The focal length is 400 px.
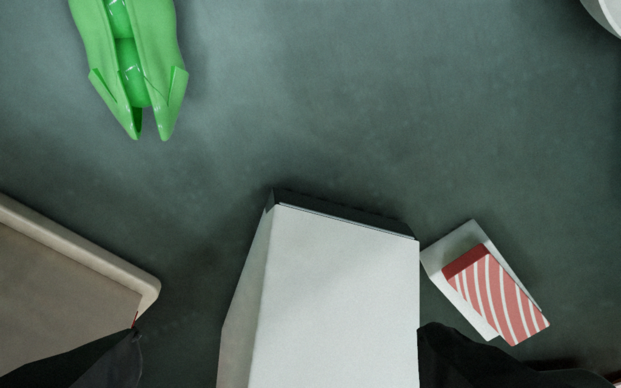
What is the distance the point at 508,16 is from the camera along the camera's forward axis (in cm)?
16.8

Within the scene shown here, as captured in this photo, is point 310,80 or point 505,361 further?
point 310,80

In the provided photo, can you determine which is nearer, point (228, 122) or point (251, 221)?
point (228, 122)

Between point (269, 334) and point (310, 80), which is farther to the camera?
point (310, 80)

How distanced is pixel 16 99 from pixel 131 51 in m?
0.067

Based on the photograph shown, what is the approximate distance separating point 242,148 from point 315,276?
6.8cm

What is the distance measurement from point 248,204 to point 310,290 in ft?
0.193

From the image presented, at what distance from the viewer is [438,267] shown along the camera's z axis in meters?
0.212

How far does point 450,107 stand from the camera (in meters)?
0.186

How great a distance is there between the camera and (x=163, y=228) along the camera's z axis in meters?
0.205

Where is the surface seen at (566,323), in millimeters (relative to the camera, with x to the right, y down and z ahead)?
(174, 88, 273)

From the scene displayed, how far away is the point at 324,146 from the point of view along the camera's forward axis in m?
0.190

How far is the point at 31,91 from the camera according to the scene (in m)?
0.165

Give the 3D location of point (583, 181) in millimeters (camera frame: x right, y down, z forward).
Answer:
(145, -7, 214)

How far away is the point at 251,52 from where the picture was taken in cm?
16.6

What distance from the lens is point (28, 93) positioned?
0.166 m

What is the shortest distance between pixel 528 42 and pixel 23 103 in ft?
0.707
